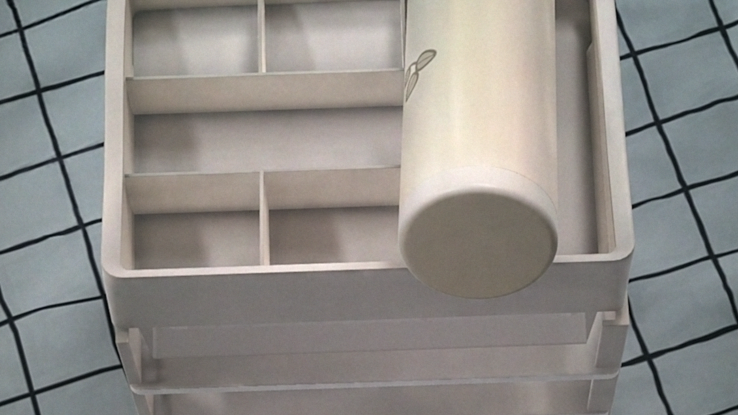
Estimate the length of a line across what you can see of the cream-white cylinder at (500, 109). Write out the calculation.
Actual span ≈ 6.1 cm
Edges: (403, 109), (555, 109)
Span in pixels = 555 - 403 = 152 px
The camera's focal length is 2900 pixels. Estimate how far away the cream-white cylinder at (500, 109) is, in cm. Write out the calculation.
Depth = focal length * actual span / span in pixels = 2900 * 6.1 / 152 = 116.4 cm
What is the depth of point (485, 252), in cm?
111.5
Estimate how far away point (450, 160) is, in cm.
110.5
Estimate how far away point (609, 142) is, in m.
1.185
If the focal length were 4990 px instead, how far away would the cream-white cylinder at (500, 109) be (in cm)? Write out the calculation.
Depth = focal length * actual span / span in pixels = 4990 * 6.1 / 152 = 200.3 cm
